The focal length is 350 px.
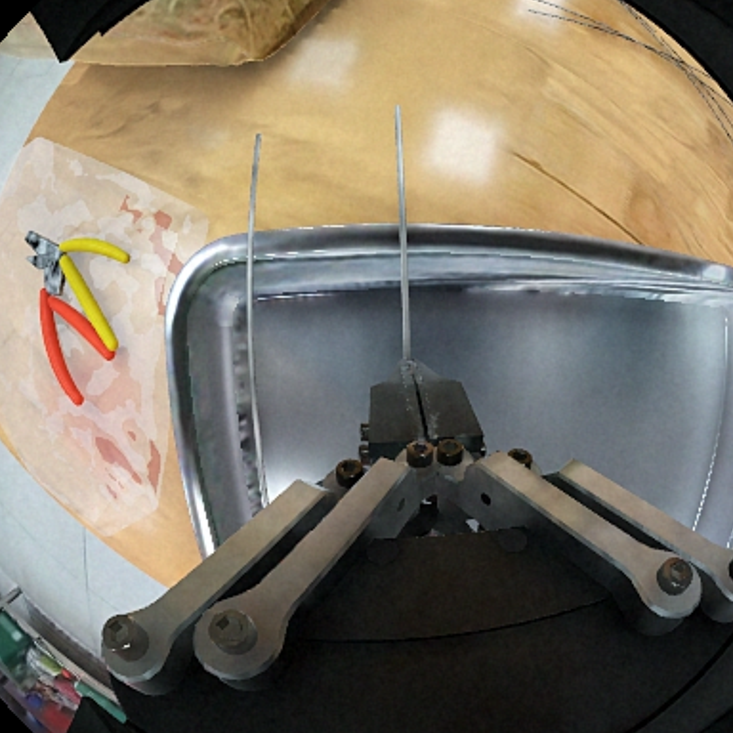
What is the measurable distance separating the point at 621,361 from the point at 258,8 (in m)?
0.302

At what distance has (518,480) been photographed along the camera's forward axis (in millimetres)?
48

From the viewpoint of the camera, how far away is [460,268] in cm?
15.4

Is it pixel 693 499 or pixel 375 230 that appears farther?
pixel 693 499

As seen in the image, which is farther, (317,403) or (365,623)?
(317,403)

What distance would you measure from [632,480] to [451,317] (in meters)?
0.175

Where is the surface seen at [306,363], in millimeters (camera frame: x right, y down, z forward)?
(-32, -2, 186)

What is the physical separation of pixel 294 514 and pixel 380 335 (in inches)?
5.63

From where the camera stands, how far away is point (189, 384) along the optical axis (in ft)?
0.487

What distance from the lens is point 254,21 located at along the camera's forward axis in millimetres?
122

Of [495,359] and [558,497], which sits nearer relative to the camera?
[558,497]

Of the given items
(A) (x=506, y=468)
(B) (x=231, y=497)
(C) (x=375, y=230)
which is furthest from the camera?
(B) (x=231, y=497)

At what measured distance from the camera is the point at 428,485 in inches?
2.40

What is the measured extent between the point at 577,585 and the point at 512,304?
165 mm

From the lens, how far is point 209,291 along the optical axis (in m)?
0.153

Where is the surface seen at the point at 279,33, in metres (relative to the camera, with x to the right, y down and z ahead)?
(-0.060, -0.214, 0.148)

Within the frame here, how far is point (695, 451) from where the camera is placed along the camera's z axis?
0.589 ft

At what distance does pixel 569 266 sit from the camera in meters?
0.142

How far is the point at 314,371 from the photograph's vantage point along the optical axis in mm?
186

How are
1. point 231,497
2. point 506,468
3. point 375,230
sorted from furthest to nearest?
point 231,497 > point 375,230 > point 506,468

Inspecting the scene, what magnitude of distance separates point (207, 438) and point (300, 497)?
5.15 inches

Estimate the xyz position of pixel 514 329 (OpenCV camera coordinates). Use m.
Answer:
(0.081, -0.021, 0.179)
